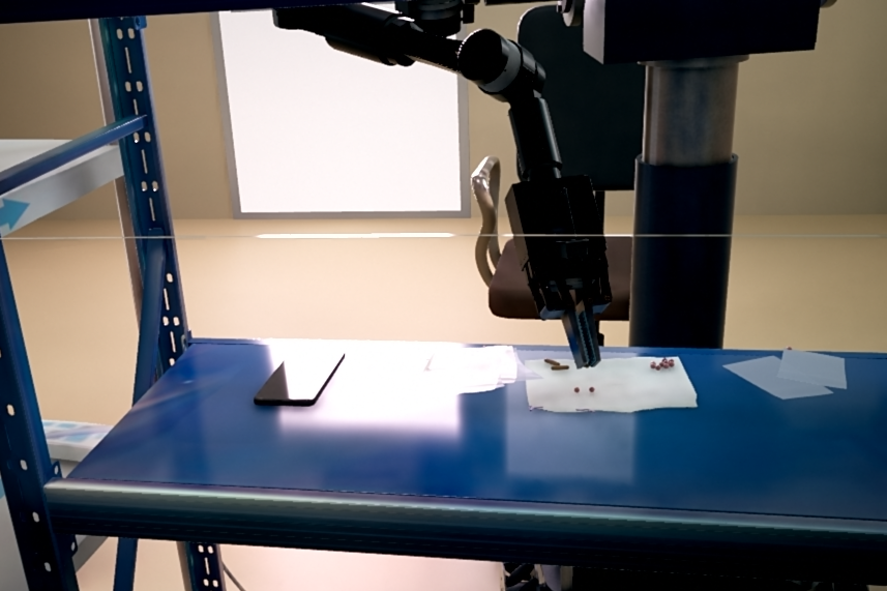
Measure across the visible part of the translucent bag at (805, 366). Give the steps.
Actual size: about 6.8 cm
Opposite edges: (781, 361), (845, 374)
Size in pixels = sqrt((845 - 781)^2 + (374 - 361)^2) = 65 px
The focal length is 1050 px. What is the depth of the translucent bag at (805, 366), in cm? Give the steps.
Depth = focal length * actual size / size in pixels = 1050 * 6.8 / 65 = 109.8 cm
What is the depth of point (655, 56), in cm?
153.1
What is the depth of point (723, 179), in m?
1.62
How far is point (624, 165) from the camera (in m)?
2.66
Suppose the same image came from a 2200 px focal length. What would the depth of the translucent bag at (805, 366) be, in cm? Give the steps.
Depth = focal length * actual size / size in pixels = 2200 * 6.8 / 65 = 230.2 cm
